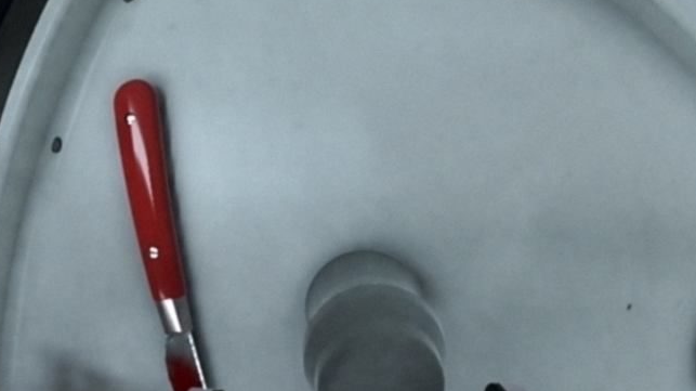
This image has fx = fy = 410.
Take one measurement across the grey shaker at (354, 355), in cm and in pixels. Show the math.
True size ≈ 3.6 cm
Opposite edges: (306, 381), (435, 314)
Size in pixels = sqrt((435 - 306)^2 + (381 - 314)^2) = 145 px
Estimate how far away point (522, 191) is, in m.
0.146
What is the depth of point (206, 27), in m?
0.140
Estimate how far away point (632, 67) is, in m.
0.137
